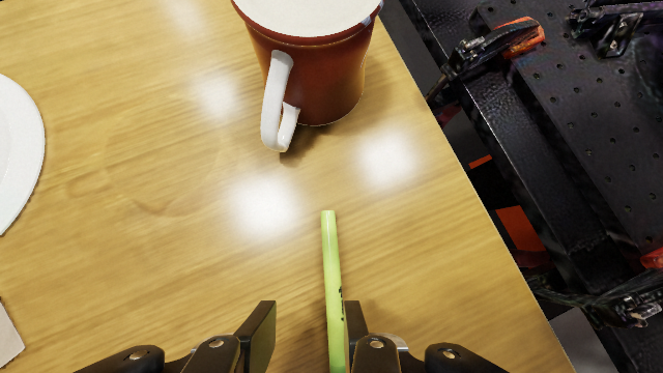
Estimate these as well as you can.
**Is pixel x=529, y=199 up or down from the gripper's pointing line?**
Up

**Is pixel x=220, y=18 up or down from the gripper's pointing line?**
Up

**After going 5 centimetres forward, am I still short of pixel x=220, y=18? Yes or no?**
Yes

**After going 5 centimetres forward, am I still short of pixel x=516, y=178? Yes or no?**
Yes

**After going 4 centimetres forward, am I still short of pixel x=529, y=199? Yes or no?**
Yes

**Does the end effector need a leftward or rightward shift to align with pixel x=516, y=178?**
Right

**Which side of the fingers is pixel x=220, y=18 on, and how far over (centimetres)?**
9.8 centimetres left

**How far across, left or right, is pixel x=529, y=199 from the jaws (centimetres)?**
17.5 centimetres right

